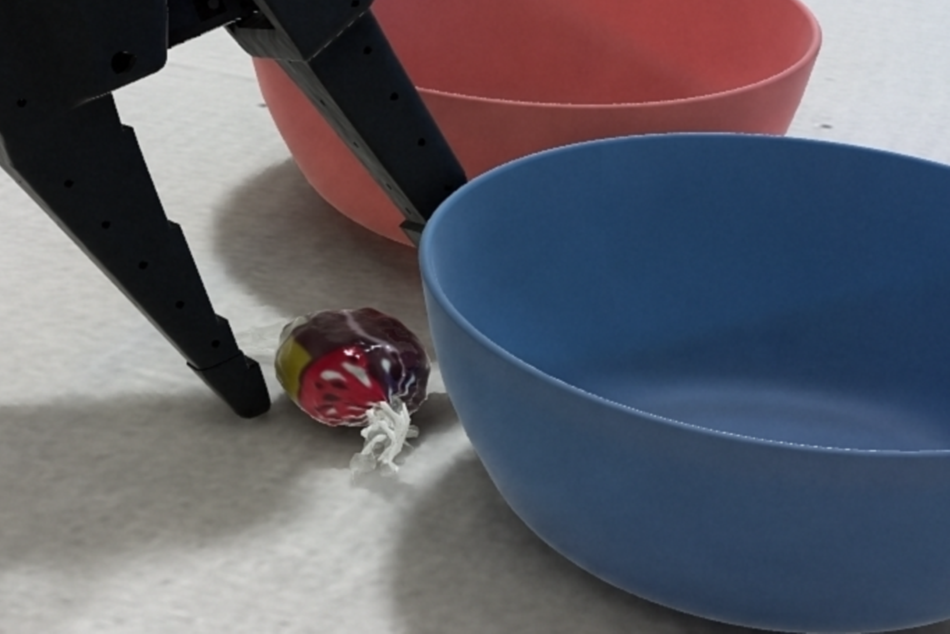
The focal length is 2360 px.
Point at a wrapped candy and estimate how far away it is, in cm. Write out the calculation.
Location: (322, 379)
Edge pixels: (307, 412), (405, 327)
Span in the image = √((405 − 307)² + (412 − 327)²) = 130 px
Physical span ≈ 2.5 cm
Depth = focal length × physical span ÷ span in the image = 2360 × 2.5 ÷ 130 = 45.4 cm
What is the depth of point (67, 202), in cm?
40.7
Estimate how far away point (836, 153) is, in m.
0.447
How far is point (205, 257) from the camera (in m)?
0.497
